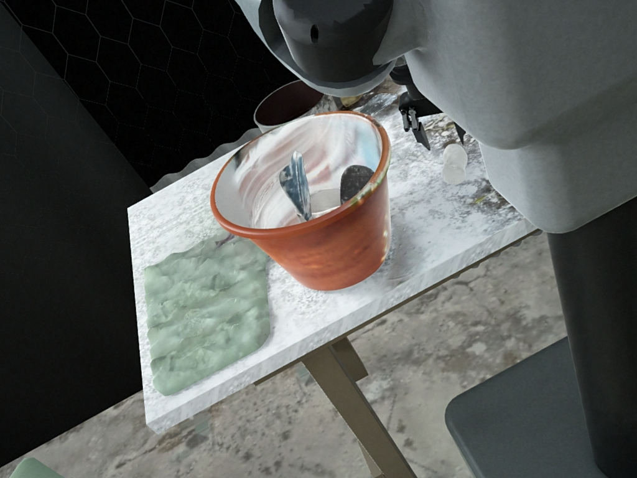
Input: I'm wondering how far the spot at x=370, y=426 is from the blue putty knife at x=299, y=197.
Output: 52.9 centimeters
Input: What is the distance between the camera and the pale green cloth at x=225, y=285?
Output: 103.6 centimeters
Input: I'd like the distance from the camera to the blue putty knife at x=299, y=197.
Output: 97.3 centimeters
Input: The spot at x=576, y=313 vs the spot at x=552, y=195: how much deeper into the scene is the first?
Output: 21.2 centimeters
